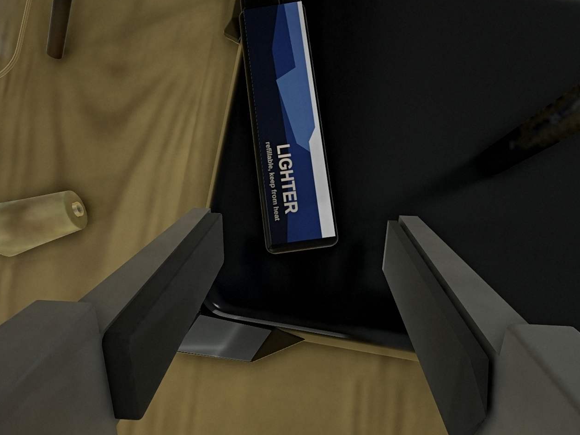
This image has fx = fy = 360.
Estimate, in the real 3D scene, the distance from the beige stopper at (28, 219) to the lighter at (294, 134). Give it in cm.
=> 9.6cm.
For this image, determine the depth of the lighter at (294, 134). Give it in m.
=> 0.109m.
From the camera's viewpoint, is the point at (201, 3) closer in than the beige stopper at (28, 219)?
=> Nope.
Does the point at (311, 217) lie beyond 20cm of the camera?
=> Nope.
